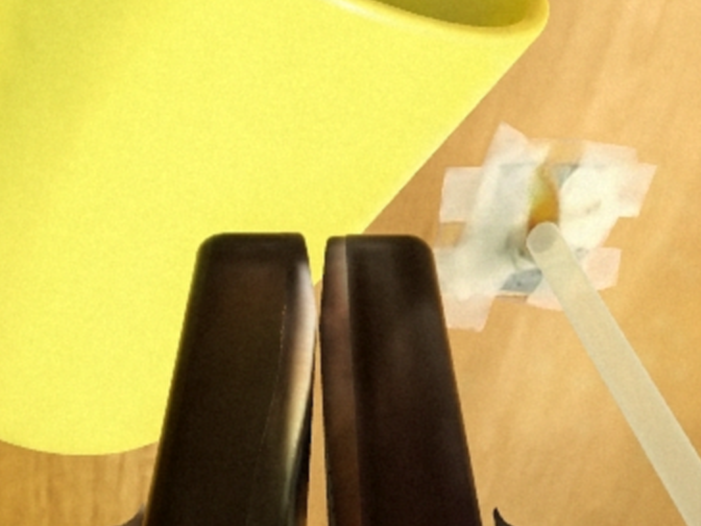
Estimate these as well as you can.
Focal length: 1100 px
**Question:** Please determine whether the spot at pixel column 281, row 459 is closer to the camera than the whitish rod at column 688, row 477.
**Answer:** yep

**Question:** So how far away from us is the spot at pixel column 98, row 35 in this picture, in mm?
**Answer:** approximately 106 mm

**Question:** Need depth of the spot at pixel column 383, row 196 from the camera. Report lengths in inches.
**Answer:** approximately 5.3 in

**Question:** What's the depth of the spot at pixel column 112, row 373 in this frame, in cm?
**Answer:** approximately 13.8 cm

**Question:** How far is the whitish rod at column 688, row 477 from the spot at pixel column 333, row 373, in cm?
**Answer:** approximately 13.0 cm

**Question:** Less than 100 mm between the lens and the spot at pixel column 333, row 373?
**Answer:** yep

